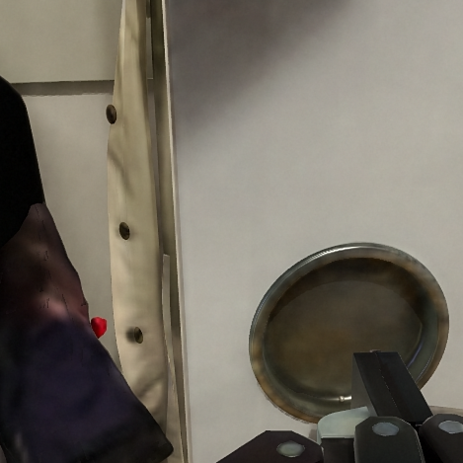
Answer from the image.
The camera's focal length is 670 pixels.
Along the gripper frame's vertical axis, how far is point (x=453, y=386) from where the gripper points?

1.9 centimeters down.

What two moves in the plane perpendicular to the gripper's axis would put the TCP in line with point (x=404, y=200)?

1.3 centimeters right, 4.3 centimeters up.

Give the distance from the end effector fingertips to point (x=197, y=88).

About 8.8 centimeters.

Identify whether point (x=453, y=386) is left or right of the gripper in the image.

Right.

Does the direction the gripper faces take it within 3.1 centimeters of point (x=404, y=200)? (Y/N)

N.

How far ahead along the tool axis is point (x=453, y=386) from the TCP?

About 4.2 centimeters.

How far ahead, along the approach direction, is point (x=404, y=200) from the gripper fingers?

About 3.1 centimeters.

